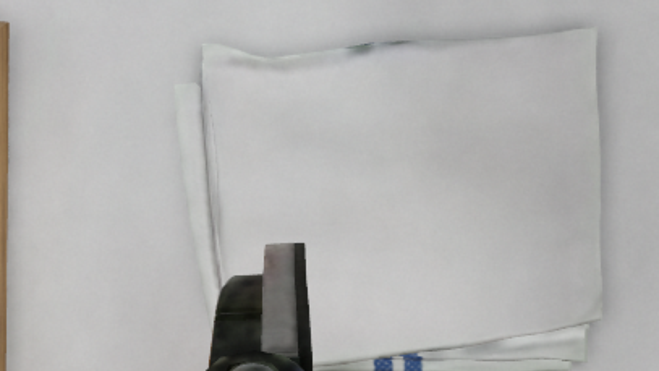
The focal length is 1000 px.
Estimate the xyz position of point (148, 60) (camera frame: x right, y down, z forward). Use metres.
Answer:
(-0.074, -0.051, 0.408)

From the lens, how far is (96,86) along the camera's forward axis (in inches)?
16.10

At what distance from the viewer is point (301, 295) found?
13.9 centimetres

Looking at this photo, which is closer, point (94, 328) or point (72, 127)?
point (72, 127)

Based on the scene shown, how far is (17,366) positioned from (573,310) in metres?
0.250

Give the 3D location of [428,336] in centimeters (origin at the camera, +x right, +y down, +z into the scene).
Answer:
(4.4, 6.7, 44.7)

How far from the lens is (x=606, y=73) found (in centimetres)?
42.6

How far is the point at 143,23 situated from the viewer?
1.323 ft

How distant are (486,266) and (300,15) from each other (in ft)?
0.445

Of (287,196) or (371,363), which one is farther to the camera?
(371,363)

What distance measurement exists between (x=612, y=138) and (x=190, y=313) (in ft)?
0.649

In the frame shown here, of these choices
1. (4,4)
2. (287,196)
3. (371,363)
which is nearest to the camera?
(4,4)

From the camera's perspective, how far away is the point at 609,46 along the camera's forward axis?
16.66 inches

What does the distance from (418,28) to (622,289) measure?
15.2 cm

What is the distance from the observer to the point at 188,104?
1.352 ft

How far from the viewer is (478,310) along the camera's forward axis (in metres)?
0.446

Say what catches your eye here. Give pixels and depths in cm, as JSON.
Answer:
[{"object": "white folded cloth", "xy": [436, 238], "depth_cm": 43.5}]

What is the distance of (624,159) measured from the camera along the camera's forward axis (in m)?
0.438
